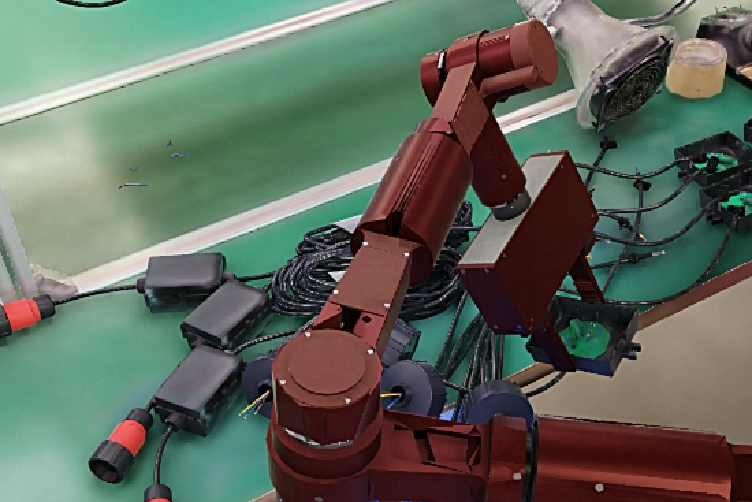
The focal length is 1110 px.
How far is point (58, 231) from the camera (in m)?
1.440
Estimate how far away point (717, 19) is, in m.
1.656
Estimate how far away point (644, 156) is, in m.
1.526
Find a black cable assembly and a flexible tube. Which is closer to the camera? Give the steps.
Black cable assembly: at (215, 378), depth: about 117.8 cm
Flexible tube: at (599, 59), depth: about 146.8 cm
Depths: 117.8 < 146.8
Answer: black cable assembly
